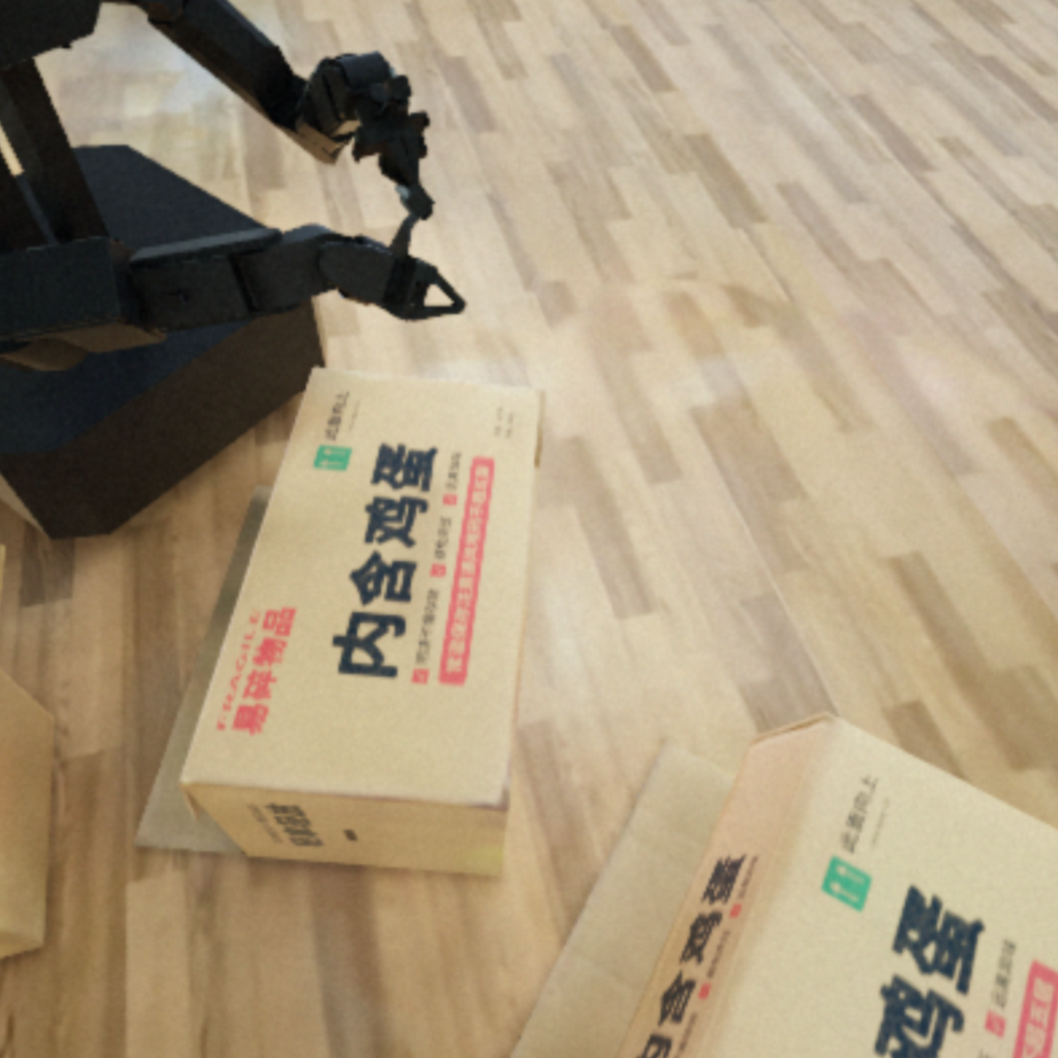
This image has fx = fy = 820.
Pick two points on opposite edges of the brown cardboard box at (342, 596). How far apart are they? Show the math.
Actual size ~ 65.6 cm
Opposite edges: (318, 861), (363, 373)
Size in the image = sqrt((363 - 318)**2 + (861 - 373)**2) = 490 px
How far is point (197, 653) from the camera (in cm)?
125.1
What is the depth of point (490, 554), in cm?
102.9
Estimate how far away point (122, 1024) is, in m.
0.976
